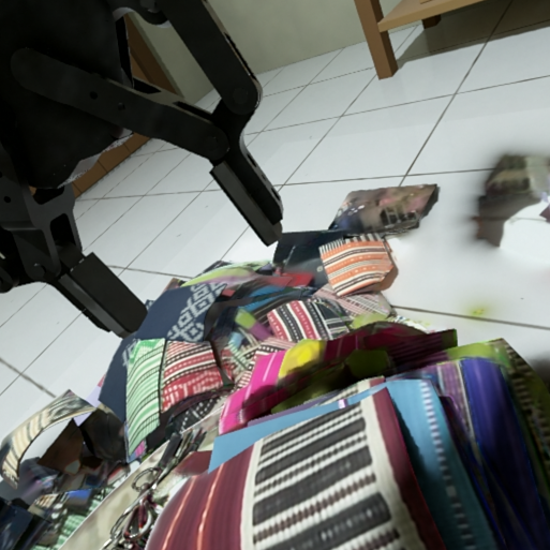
Of the spot at pixel (248, 103) and the spot at pixel (148, 210), the one nearer the lens is the spot at pixel (248, 103).
Of the spot at pixel (444, 225) and the spot at pixel (236, 123), the one nearer the lens is the spot at pixel (236, 123).
Of the spot at pixel (432, 236) and the spot at pixel (130, 104), the one nearer the lens is the spot at pixel (130, 104).
Seen from the camera, the spot at pixel (217, 247) lies at a depth of 0.893 metres.
The spot at pixel (248, 103) lies at a distance from the spot at pixel (130, 104) of about 0.038 metres.
The distance of the spot at pixel (444, 225) from the spot at pixel (236, 123) is about 0.533 metres.
